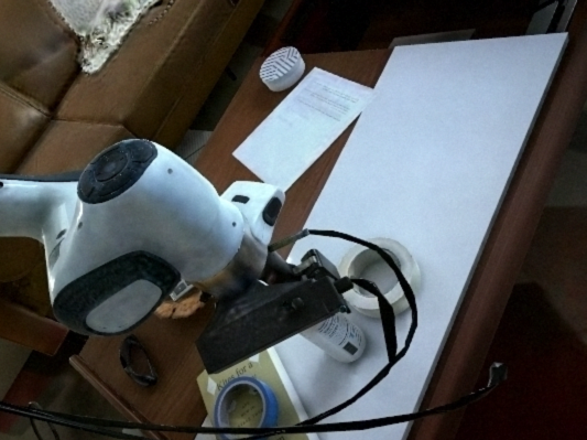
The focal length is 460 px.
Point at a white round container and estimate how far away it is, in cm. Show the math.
Location: (301, 70)
Opposite edges: (273, 90), (305, 64)
Size in the image = sqrt((305 - 273)^2 + (90 - 64)^2) = 41 px
True size ≈ 9.3 cm
Depth = focal length * true size / size in the image = 460 * 9.3 / 41 = 104.3 cm
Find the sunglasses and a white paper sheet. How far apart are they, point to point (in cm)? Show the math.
Sunglasses: pixel (126, 361), depth ≈ 91.7 cm
White paper sheet: pixel (323, 100), depth ≈ 98.4 cm
Offset in the image plane ≈ 67.7 cm
Depth offset = 98.4 - 91.7 = 6.7 cm
Total distance = sqrt(offset in the image plane^2 + depth offset^2) = sqrt(67.7^2 + 6.7^2) = 68.0 cm
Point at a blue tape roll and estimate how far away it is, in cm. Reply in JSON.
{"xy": [262, 388], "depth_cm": 66.1}
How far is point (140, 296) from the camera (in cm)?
38.2
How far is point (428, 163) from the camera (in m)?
0.756
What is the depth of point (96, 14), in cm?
184.3
